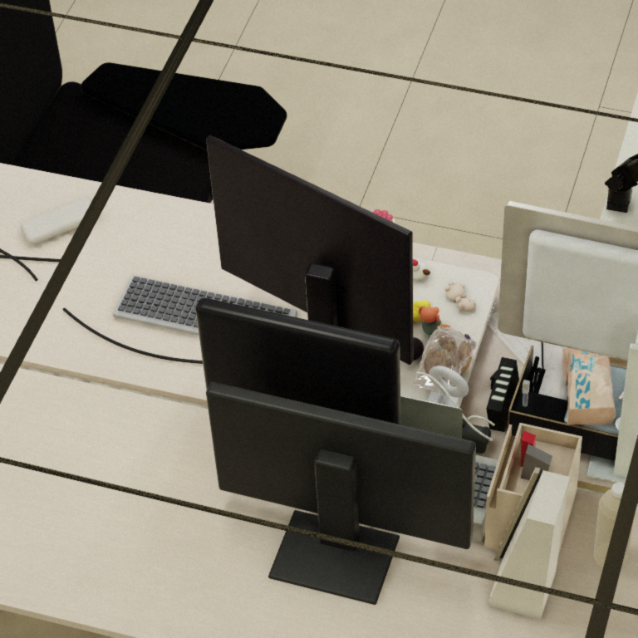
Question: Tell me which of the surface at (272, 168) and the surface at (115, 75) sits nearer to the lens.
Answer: The surface at (272, 168).

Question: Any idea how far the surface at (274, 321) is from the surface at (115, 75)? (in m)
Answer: 1.86 m.

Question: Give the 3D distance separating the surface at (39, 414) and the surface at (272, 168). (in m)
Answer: 0.84 m.

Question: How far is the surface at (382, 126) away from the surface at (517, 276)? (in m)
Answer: 2.08 m.

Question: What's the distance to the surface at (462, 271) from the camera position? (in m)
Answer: 4.56 m.

